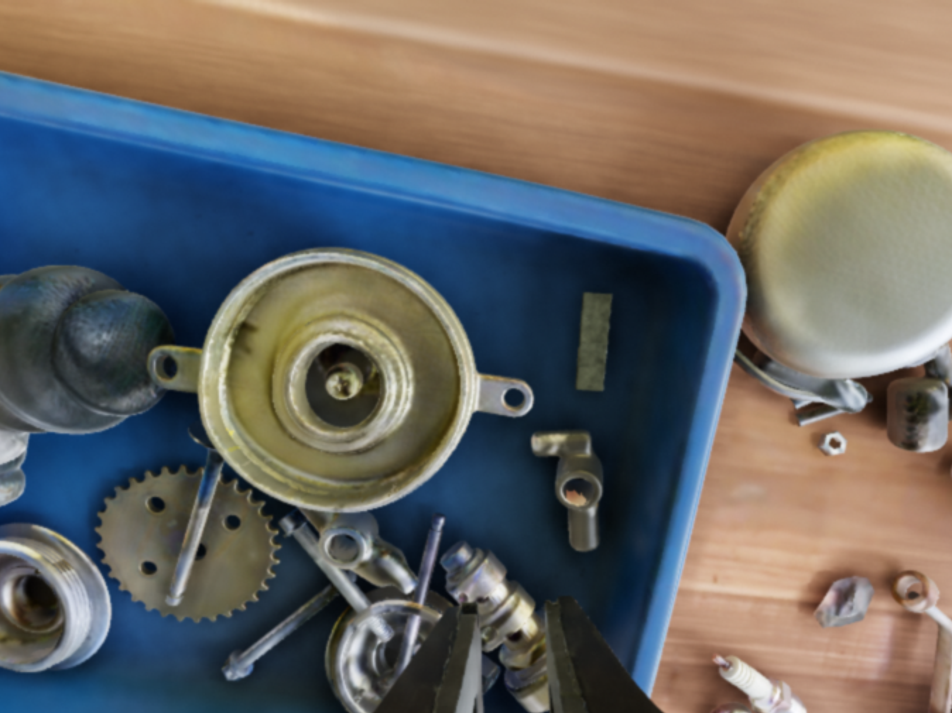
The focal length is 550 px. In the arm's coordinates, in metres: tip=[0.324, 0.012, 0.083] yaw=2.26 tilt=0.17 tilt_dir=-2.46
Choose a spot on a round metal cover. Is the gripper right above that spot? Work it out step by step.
Round metal cover: pixel (849, 301)
Where the gripper would land: (511, 461)
Offset right in the image ≈ 0.091 m
Offset up in the image ≈ 0.049 m
Image right, in the arm's axes = (cos(yaw), sin(yaw)) = (cos(2.26), sin(2.26)) = (-0.636, 0.772)
Image up, in the arm's axes = (-sin(yaw), cos(yaw)) = (-0.772, -0.636)
Move = offset right * image right + offset up * image up = 0.091 * (-0.636, 0.772) + 0.049 * (-0.772, -0.636) = (-0.096, 0.039) m
Goal = tip + move = (0.324, 0.012) + (-0.096, 0.039) = (0.228, 0.051) m
Distance to move = sqrt((-0.096)^2 + 0.039^2) = 0.104 m
Lined up (within 0.02 m)? 0.104 >= 0.02, so no
